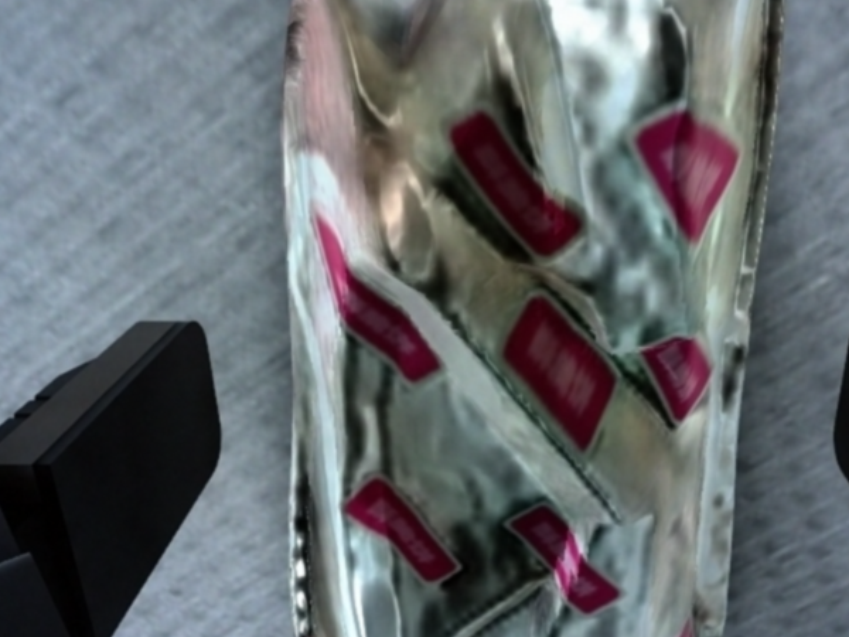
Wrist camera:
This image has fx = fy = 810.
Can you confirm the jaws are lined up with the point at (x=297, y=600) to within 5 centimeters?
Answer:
Nope.
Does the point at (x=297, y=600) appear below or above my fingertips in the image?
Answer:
The point at (x=297, y=600) appears below the fingertips in the image.
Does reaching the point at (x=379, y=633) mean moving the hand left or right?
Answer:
Left, I think.
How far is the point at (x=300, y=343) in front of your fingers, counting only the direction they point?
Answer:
About 3 centimeters.
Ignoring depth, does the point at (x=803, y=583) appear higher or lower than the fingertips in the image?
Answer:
In the image, the point at (x=803, y=583) appears lower than the fingertips.
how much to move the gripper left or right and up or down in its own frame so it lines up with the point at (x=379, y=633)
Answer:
It's 3 centimeters to the left and 7 centimeters down in the gripper's frame.
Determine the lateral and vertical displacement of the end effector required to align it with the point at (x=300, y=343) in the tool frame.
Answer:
Aligning the claw with the point at (x=300, y=343) in the gripper's own frame takes 4 centimeters to the left and 1 centimeter down.
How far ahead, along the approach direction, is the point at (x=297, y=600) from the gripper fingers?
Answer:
It's 3 centimeters.
